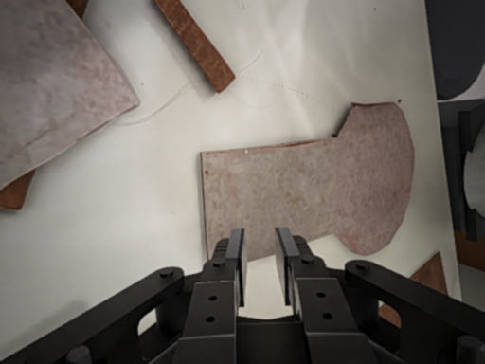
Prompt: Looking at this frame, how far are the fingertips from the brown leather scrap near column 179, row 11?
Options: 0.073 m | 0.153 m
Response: 0.153 m

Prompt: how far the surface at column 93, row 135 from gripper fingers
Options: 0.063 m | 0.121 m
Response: 0.121 m

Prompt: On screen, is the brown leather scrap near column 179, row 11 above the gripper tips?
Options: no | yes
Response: yes

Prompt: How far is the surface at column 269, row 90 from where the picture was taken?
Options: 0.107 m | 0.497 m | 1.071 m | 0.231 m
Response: 0.231 m

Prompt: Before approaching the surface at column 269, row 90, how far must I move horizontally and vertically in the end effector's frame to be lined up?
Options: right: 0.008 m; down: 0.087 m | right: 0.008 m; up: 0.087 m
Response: right: 0.008 m; up: 0.087 m

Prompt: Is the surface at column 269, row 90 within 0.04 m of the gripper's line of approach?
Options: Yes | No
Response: No

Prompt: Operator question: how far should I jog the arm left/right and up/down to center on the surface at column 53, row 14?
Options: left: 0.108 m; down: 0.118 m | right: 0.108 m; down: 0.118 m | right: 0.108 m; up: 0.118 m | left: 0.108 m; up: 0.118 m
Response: left: 0.108 m; up: 0.118 m

